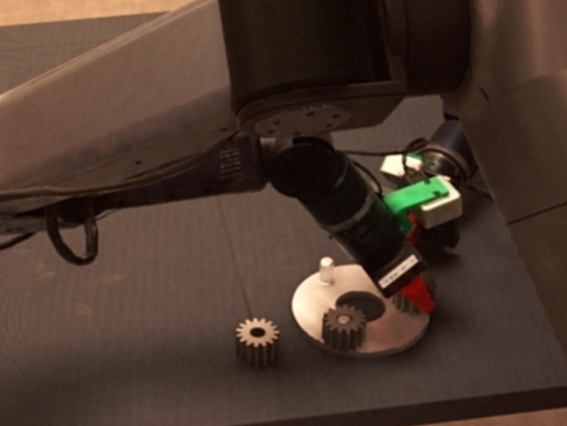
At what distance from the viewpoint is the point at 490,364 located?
1.11 meters

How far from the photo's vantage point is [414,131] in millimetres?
1460

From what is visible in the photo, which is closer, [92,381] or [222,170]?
[222,170]

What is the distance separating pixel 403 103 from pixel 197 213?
0.36m

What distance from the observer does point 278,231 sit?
50.43 inches

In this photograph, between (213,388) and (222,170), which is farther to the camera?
(213,388)

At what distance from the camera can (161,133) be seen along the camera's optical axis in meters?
0.74

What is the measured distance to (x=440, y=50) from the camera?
68.7 centimetres

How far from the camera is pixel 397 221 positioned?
108.3cm

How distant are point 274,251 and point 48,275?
24.8 centimetres

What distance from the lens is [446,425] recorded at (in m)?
2.28

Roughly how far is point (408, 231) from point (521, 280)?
7.33 inches

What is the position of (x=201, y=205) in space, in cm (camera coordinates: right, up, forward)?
(-9.5, 0.8, 132.0)

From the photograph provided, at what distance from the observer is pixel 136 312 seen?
1.16m

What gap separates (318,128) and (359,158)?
0.69 m

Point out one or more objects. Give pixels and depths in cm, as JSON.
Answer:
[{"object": "silver round plate", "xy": [321, 292], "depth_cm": 118.0}, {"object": "silver planetary gear", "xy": [342, 335], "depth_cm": 109.6}]

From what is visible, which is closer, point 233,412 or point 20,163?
point 20,163

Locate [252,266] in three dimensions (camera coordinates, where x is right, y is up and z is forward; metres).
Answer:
(-0.033, -0.057, 1.228)
